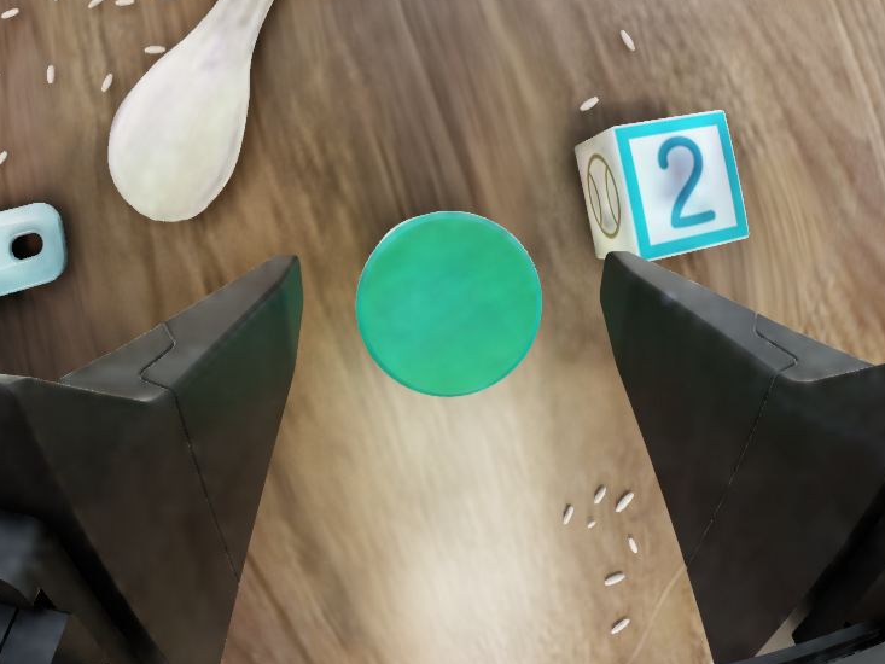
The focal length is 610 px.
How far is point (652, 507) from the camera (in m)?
0.153
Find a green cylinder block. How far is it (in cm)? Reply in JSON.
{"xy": [431, 271], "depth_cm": 9.2}
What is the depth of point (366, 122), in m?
0.152
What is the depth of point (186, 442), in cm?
6.2
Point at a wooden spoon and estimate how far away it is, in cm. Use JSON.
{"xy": [166, 153], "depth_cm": 15.1}
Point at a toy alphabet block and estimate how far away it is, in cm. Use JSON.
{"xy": [690, 169], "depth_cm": 12.2}
